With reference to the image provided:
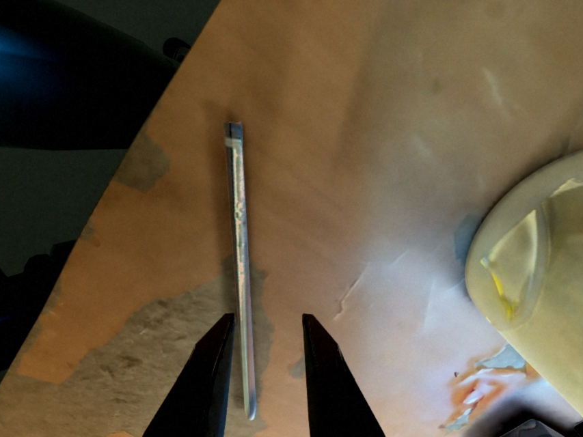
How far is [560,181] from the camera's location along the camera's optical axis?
0.389 feet

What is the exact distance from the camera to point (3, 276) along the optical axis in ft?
0.862

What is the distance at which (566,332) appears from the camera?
3.93 inches

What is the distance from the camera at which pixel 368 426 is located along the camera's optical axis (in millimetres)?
72

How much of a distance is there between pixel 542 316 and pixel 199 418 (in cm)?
11.8

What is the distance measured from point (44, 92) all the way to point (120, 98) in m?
0.049

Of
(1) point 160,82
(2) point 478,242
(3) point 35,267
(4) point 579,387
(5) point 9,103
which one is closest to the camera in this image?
(4) point 579,387

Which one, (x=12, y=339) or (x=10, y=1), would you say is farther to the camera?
(x=12, y=339)

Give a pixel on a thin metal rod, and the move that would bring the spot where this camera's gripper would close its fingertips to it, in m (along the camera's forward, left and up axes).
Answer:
(232, 177), offset (0.007, 0.015, 0.052)

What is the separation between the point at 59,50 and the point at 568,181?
26.2 centimetres

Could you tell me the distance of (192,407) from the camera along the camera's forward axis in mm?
68

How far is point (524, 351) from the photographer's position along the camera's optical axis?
0.123m

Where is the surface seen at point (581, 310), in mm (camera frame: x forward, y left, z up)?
(96, -90, -29)

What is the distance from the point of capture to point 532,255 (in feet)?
0.372

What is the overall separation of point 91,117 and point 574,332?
0.276 m

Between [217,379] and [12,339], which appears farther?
[12,339]

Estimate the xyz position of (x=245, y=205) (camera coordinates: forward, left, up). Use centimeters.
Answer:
(12.1, 2.0, 0.5)

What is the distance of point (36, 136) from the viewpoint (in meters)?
0.181
